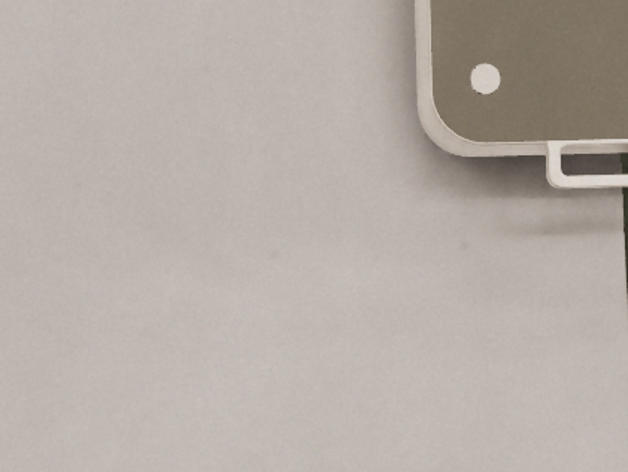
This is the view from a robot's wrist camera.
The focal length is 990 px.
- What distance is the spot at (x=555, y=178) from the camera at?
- 19.6cm or so.
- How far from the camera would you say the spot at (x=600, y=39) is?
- Approximately 19.6cm.
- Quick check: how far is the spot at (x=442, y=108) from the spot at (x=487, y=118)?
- Approximately 0.9cm.
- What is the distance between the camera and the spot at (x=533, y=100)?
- I'd say 19.7cm.
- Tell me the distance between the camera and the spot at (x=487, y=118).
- 19.7cm or so.
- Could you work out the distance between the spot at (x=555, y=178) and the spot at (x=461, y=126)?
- It comes to 2.1cm.
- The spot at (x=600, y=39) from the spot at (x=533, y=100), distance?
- Roughly 1.8cm in a straight line.
